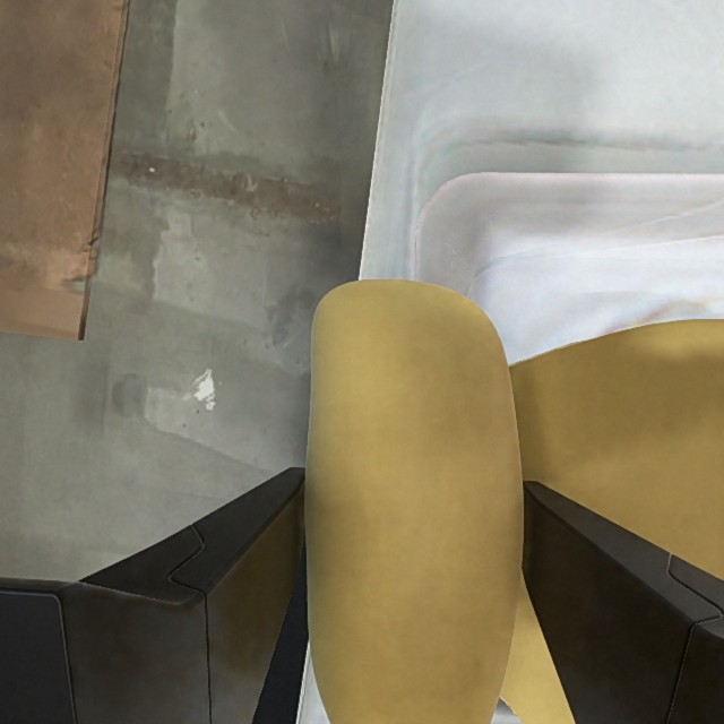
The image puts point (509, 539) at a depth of 9.0 cm.
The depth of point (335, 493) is 9.0 cm.
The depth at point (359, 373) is 8.9 cm.
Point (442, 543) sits 8.5 cm from the camera.
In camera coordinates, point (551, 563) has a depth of 8.5 cm.
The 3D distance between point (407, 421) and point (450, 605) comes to 3.2 cm.
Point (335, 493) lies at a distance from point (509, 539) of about 3.2 cm.
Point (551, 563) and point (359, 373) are 4.6 cm apart.
